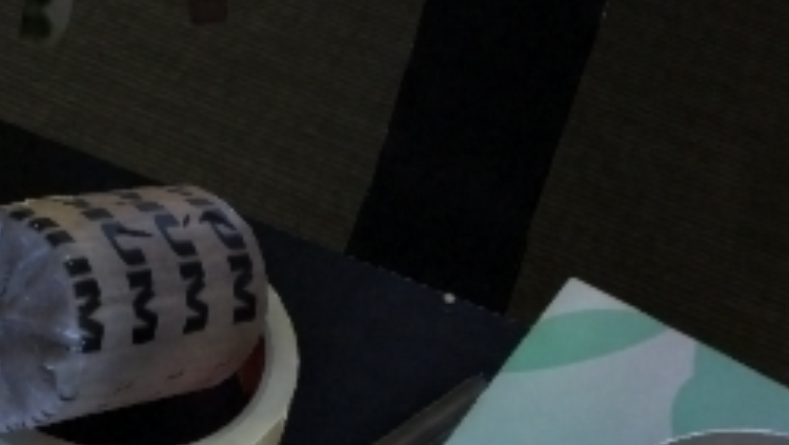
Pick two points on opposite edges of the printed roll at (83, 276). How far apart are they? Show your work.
True size ≈ 4.8 cm
Endpoints: (66, 199), (113, 406)
Size in pixels = sqrt((113 - 66)^2 + (406 - 199)^2) = 212 px
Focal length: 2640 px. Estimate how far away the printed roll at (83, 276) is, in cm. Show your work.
Depth = focal length * true size / size in pixels = 2640 * 4.8 / 212 = 59.8 cm
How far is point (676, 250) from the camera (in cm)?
182.8
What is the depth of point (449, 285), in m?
1.223
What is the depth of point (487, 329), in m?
0.691
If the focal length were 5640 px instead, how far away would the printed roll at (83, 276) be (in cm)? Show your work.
Depth = focal length * true size / size in pixels = 5640 * 4.8 / 212 = 127.7 cm
